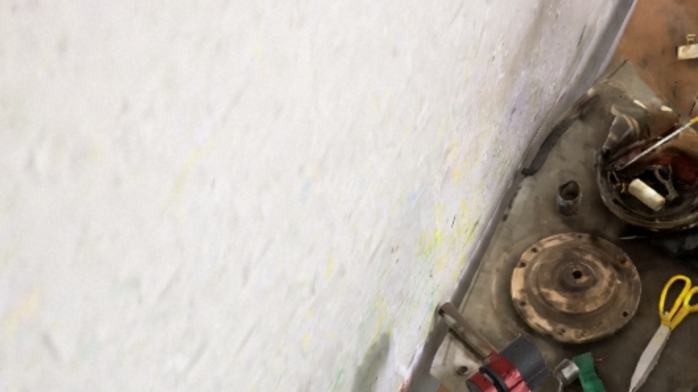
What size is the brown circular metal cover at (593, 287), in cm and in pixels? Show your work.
Actual span ≈ 22.3 cm
Opposite edges: (510, 287), (640, 287)
Span in pixels = 640 - 510 = 130 px
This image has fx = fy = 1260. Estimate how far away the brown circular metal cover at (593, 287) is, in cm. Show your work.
Depth = focal length · actual span / span in pixels = 1260 · 22.3 / 130 = 216.1 cm
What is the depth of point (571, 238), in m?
2.23
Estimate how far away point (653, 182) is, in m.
2.28
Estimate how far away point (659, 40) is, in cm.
248.6
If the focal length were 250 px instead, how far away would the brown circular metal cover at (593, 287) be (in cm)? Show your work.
Depth = focal length · actual span / span in pixels = 250 · 22.3 / 130 = 42.9 cm
